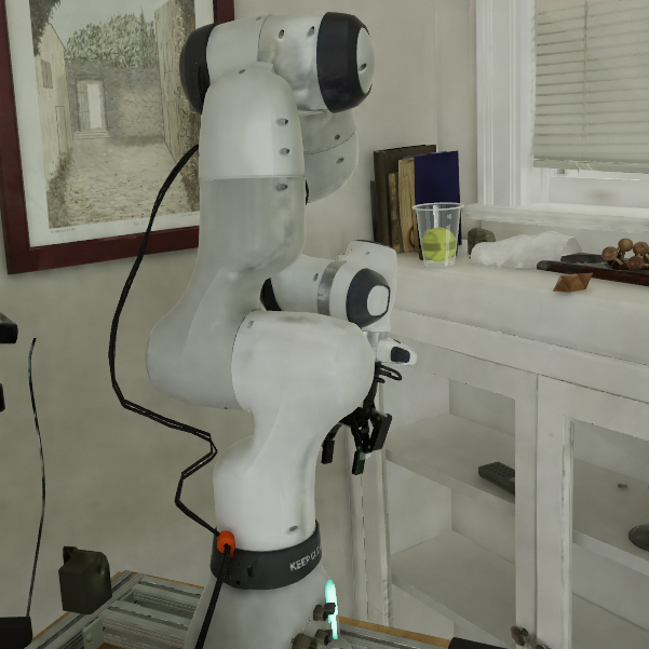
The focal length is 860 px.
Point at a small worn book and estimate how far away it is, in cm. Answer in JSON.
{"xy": [394, 229], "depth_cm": 176.2}
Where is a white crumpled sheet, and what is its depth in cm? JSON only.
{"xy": [531, 251], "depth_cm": 152.4}
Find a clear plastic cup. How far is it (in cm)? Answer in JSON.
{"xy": [435, 229], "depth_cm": 157.4}
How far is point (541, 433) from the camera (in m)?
1.409
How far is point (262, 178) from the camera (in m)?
0.838
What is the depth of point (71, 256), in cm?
147.6
